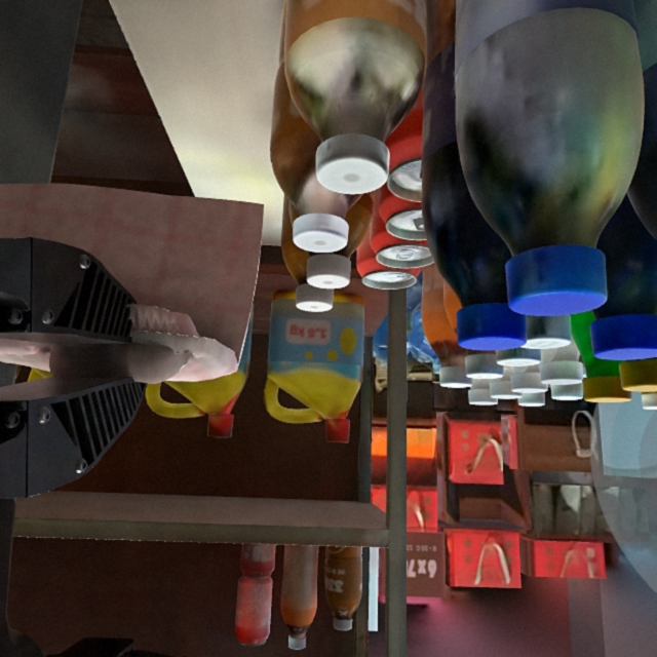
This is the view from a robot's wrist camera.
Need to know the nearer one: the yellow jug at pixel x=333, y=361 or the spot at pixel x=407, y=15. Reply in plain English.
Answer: Looking at the yellow jug at pixel x=333, y=361 and the spot at pixel x=407, y=15, what sits nearer the lens is the spot at pixel x=407, y=15.
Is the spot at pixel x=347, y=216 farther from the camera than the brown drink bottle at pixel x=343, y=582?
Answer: No
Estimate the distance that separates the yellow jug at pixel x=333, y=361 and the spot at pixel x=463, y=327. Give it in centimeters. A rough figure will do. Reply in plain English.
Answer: The yellow jug at pixel x=333, y=361 and the spot at pixel x=463, y=327 are 58 cm apart.
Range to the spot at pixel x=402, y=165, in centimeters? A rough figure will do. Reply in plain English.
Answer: The camera is separated from the spot at pixel x=402, y=165 by 31 cm.
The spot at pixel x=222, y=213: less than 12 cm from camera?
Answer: No
